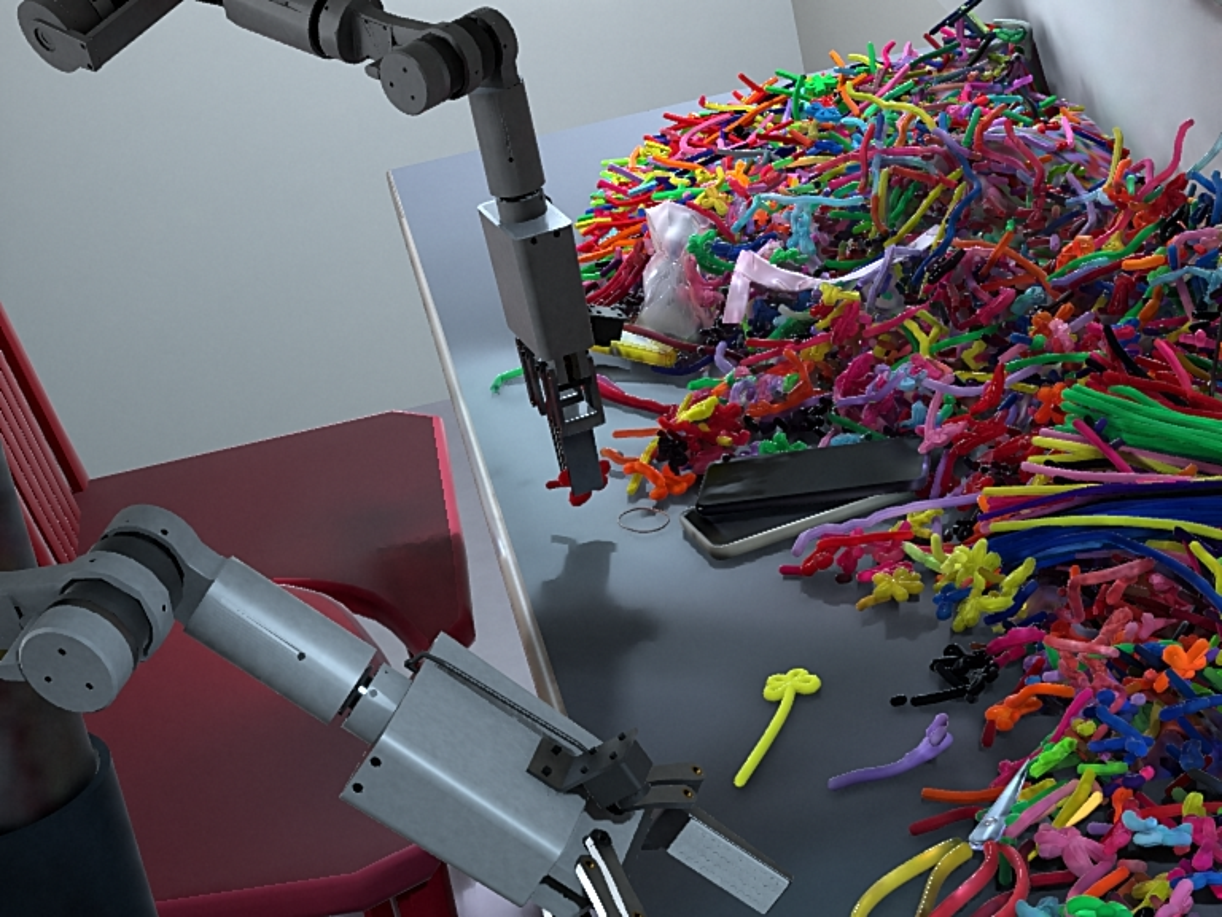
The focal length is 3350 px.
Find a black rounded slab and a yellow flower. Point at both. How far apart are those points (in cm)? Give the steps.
Black rounded slab: at (895, 470), depth ≈ 237.1 cm
Yellow flower: at (895, 585), depth ≈ 220.0 cm
Offset across the image ≈ 7.6 cm
Depth offset = 237.1 - 220.0 = 17.1 cm
Total distance = sqrt(offset across the image^2 + depth offset^2) = sqrt(7.6^2 + 17.1^2) = 18.7 cm
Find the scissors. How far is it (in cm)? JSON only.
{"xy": [984, 833], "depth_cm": 189.2}
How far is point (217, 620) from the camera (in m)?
1.462
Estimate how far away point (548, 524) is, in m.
2.457
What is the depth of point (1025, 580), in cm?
217.0
